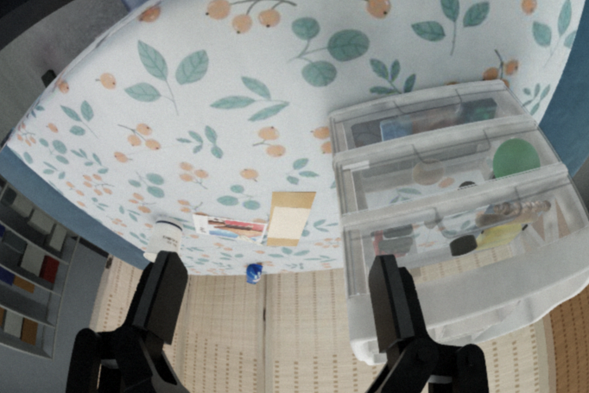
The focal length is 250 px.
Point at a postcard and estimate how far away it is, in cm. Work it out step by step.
Location: (216, 228)
Edges: (194, 224), (264, 233)
Span in pixels = sqrt((264 - 194)**2 + (233 - 224)**2) = 71 px
Real span ~ 14.0 cm
Depth = focal length * real span / span in pixels = 250 * 14.0 / 71 = 49.3 cm
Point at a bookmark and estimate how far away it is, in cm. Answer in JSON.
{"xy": [295, 214], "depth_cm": 42.7}
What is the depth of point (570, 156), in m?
0.298
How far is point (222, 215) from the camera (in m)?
0.436
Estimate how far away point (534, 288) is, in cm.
10.1
